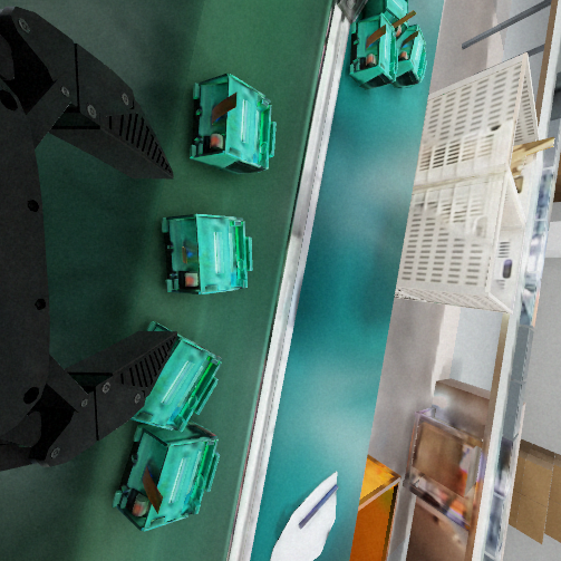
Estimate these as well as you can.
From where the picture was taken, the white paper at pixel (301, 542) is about 16.5 inches away.
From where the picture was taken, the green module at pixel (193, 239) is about 9.3 inches away.
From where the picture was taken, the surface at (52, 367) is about 3.3 inches away.
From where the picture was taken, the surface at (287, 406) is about 14.8 inches away.
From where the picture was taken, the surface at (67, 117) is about 3.9 inches away.
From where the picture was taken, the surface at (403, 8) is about 16.1 inches away.
